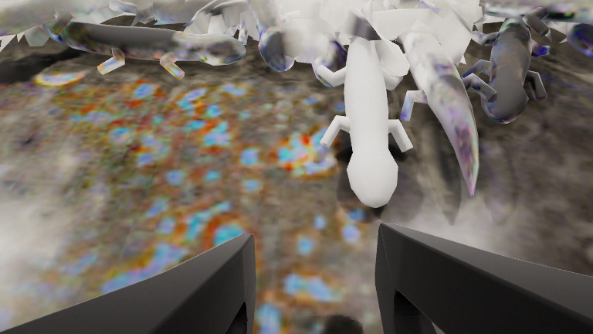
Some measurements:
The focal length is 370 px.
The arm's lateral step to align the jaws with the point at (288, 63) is 0.7 centimeters to the left.
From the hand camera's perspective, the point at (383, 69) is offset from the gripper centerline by 3.3 centimeters up.
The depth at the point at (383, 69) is 13.0 centimeters.
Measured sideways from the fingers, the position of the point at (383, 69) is 2.6 centimeters to the right.
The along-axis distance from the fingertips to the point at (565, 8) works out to 7.4 centimeters.
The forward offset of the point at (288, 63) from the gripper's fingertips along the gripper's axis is 7.6 centimeters.
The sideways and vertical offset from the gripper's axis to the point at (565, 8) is 9.1 centimeters to the right and 5.3 centimeters up.
